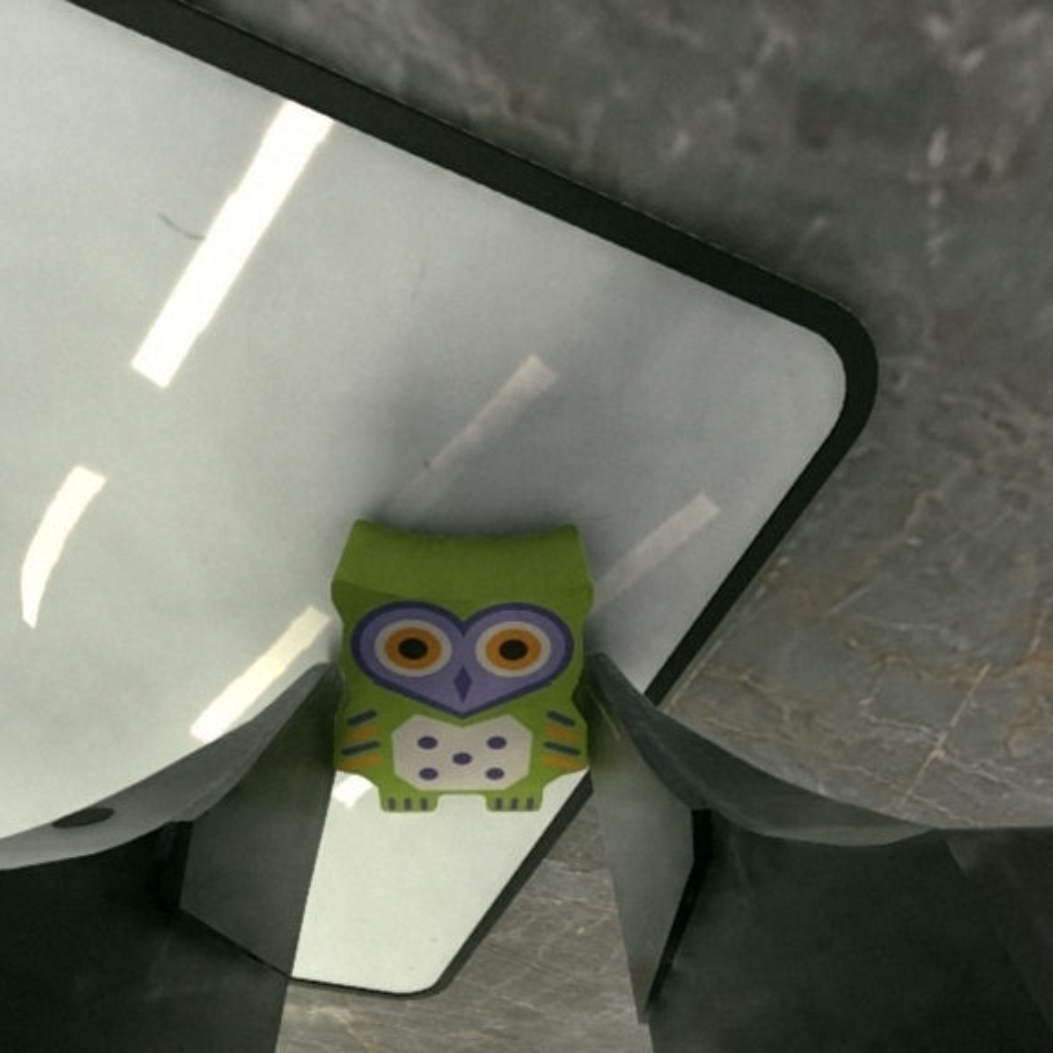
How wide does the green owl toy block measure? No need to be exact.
about 5 centimetres
